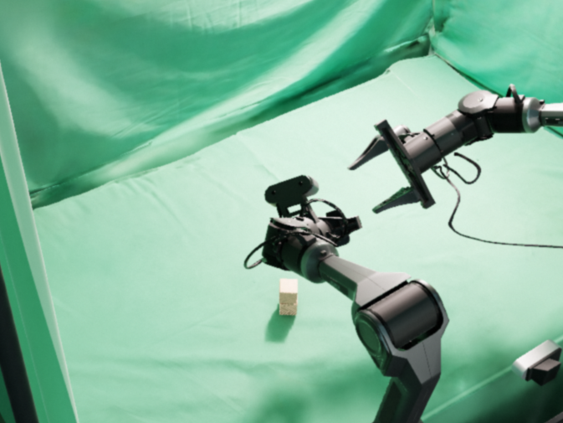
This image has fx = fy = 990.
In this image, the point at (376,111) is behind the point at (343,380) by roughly 0.47 meters.
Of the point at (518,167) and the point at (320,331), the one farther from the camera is the point at (518,167).
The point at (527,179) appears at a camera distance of 1.97 meters.
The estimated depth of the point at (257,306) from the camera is 1.72 meters.
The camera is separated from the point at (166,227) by 1.84 meters.
